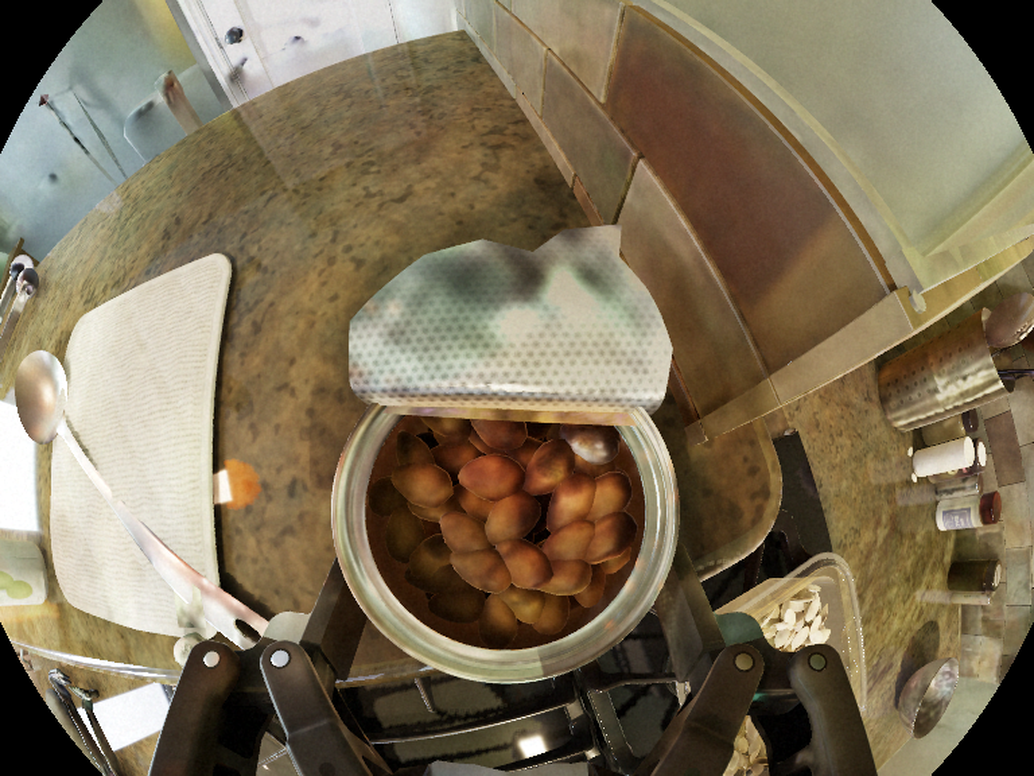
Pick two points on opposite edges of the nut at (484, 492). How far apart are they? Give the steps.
Real size ≈ 3.1 cm
Endpoints: (456, 553), (504, 451)
Apparent size = sqrt((504 - 456)^2 + (553 - 451)^2) = 113 px
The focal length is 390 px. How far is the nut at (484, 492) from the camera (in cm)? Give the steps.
Depth = focal length * real size / apparent size = 390 * 3.1 / 113 = 10.7 cm
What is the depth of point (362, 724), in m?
0.242
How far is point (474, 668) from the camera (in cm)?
7.7
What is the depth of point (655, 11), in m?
0.077
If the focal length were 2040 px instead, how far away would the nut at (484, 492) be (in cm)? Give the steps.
Depth = focal length * real size / apparent size = 2040 * 3.1 / 113 = 56.0 cm
